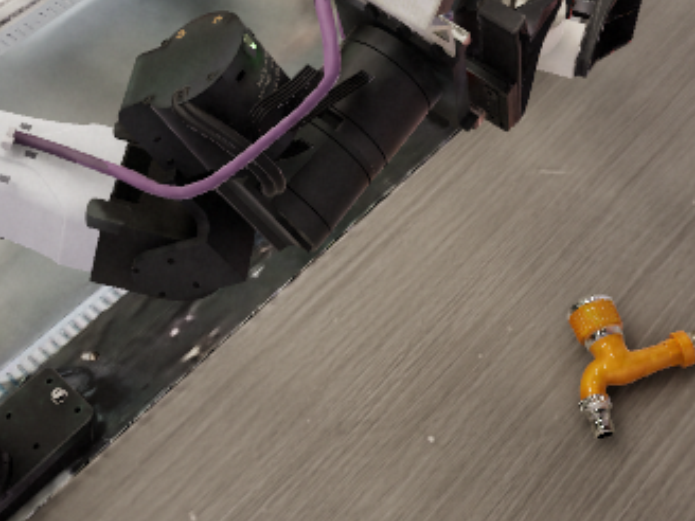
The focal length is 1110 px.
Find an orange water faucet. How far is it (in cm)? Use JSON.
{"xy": [596, 322], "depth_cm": 85.6}
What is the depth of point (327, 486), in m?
0.83
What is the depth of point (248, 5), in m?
1.23
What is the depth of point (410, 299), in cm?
93.8
